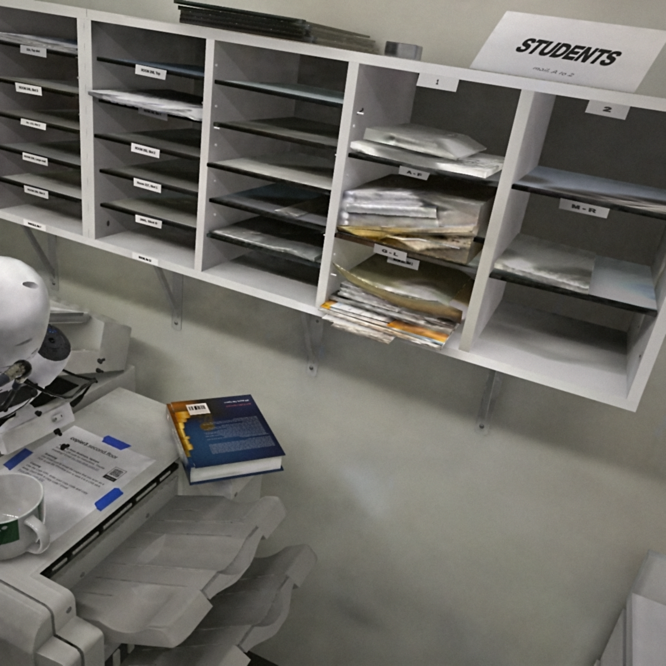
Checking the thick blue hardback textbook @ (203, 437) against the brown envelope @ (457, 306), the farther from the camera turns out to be the thick blue hardback textbook.
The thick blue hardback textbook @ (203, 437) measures 7.9 inches across.
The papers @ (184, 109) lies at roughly 41.0 inches from the camera.
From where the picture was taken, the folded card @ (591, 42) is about 31.8 inches away.
